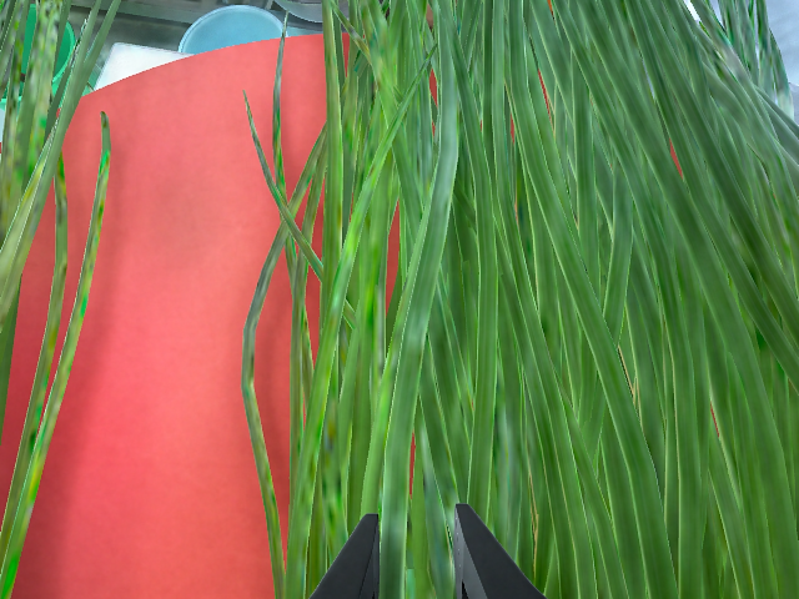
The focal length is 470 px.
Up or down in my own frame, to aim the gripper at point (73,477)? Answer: Down
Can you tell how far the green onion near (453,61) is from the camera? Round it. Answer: 15 centimeters
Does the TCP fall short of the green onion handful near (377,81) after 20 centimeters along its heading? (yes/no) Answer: No
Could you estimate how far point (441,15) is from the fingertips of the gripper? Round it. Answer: 15 centimeters
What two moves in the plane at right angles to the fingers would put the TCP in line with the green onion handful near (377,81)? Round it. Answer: 1 centimeter to the left, then 10 centimeters up
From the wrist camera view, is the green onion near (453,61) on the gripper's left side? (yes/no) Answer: No
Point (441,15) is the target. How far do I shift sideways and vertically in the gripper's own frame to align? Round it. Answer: 1 centimeter to the right / 12 centimeters up
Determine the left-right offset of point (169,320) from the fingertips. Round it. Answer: 8 centimeters to the left
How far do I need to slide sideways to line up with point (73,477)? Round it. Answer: 11 centimeters to the left
